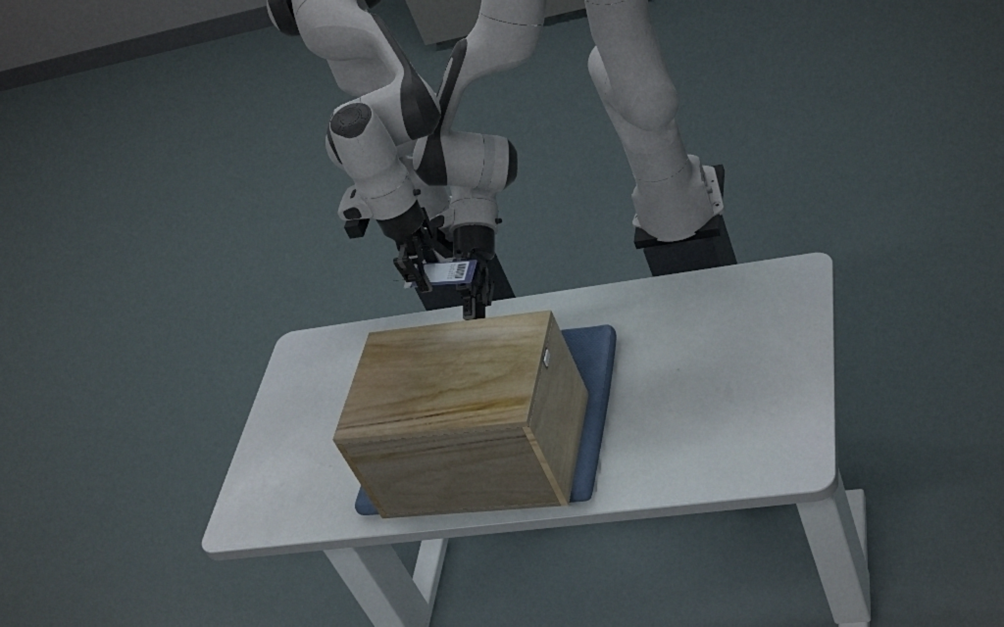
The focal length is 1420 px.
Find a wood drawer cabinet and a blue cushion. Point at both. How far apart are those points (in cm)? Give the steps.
Wood drawer cabinet: at (441, 425), depth ≈ 227.5 cm
Blue cushion: at (590, 350), depth ≈ 259.9 cm
Offset across the image ≈ 28.2 cm
Depth offset = 259.9 - 227.5 = 32.4 cm
Distance = sqrt(offset across the image^2 + depth offset^2) = sqrt(28.2^2 + 32.4^2) = 43.0 cm
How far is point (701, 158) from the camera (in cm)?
421.3
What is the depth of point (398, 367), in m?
2.416
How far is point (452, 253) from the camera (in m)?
2.594
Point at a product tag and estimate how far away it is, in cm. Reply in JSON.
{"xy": [464, 270], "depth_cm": 239.7}
